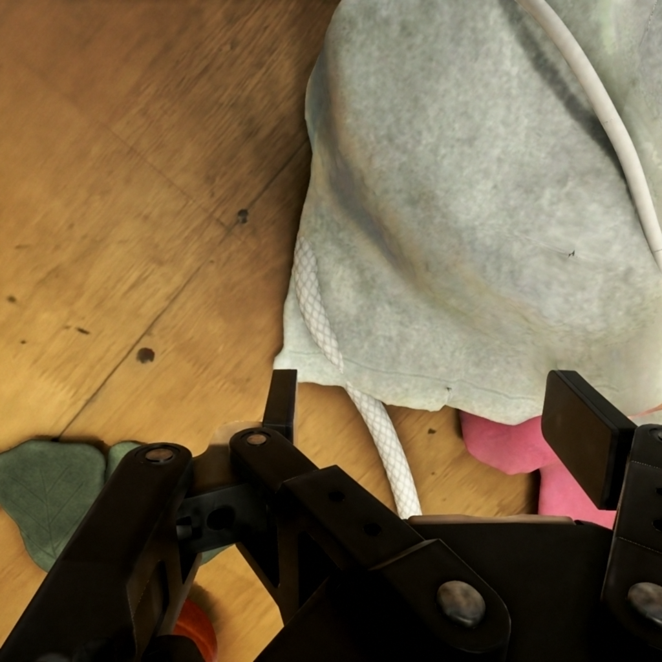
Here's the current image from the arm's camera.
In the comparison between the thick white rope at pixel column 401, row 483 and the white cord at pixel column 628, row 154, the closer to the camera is the white cord.
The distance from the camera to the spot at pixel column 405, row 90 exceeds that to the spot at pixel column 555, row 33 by 3.2 cm.
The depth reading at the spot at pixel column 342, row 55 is 21.2 cm.
